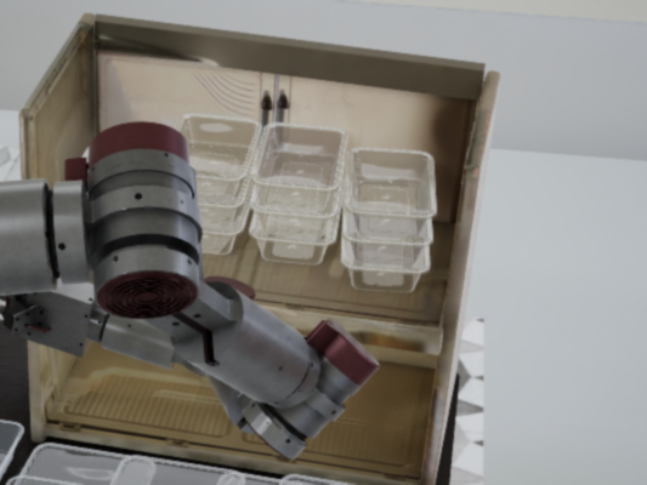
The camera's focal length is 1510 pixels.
point [136, 448] depth from viewpoint ... 2.1 meters
depth of point [191, 334] ... 1.4 meters
Distance (point [94, 22], point [92, 386]) ... 0.5 meters
